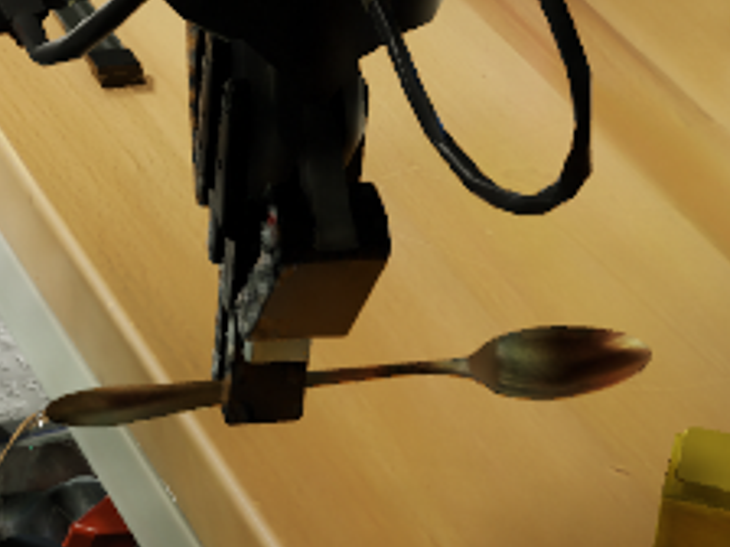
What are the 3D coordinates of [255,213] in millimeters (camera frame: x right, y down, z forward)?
(-27, -15, 688)

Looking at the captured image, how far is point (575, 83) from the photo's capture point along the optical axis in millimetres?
494

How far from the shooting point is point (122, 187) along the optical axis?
3.117 feet

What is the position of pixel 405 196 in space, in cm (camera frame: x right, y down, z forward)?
(1.4, -2.7, 95.9)

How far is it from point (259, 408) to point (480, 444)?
12.4cm

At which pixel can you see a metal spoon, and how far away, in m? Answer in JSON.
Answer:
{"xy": [552, 350], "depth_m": 0.770}

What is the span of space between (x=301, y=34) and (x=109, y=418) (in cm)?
14.0

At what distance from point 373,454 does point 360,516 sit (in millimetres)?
32

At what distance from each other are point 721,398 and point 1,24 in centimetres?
37.6

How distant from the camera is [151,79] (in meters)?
1.018

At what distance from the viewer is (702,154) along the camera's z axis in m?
1.002

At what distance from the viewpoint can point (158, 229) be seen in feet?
3.044

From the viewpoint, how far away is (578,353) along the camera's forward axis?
769mm

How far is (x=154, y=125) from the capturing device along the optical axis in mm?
989

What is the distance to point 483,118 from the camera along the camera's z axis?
1.012 m
